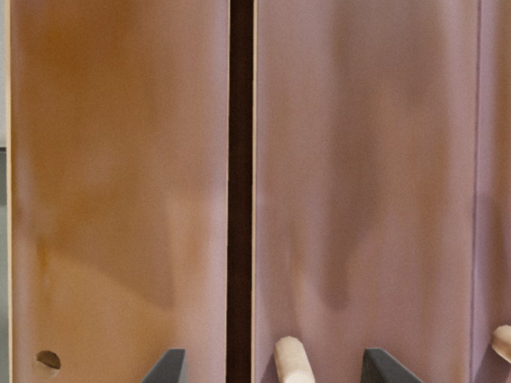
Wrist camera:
**Current distance from fingertips to the point at (231, 64), in inches? A rough figure will do.**
3 in

**Can you tell how far the point at (231, 217) is from the camera, in inches? A rough figure will do.**
6 in

